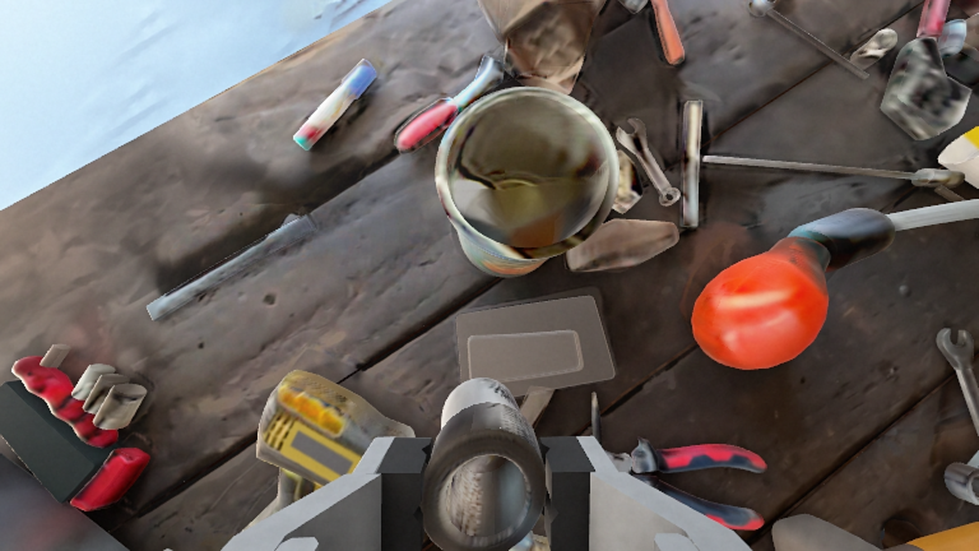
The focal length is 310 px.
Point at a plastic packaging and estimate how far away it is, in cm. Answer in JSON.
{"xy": [485, 339], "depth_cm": 28.4}
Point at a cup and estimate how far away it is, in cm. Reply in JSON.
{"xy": [507, 185], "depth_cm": 31.7}
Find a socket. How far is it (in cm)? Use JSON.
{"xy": [500, 472], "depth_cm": 9.2}
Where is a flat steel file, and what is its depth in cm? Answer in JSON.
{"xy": [231, 265], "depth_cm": 30.2}
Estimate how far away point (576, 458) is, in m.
0.071
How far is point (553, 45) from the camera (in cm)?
29.2
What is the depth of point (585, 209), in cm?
21.4
